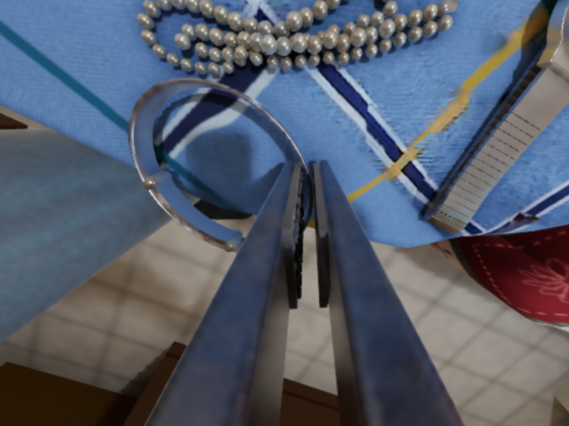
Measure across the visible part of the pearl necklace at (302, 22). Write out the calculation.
Physical span ~ 12.2 cm
Edges: (142, 39), (456, 7)
Span in the image = sqrt((456 - 142)**2 + (39 - 7)**2) = 316 px
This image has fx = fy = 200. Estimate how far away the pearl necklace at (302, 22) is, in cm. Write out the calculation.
Depth = focal length * physical span / span in the image = 200 * 12.2 / 316 = 7.7 cm
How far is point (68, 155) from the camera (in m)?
0.197
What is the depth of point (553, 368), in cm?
105.3
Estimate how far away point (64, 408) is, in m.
0.963
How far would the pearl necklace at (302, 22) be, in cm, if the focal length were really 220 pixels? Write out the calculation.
Depth = focal length * physical span / span in the image = 220 * 12.2 / 316 = 8.5 cm
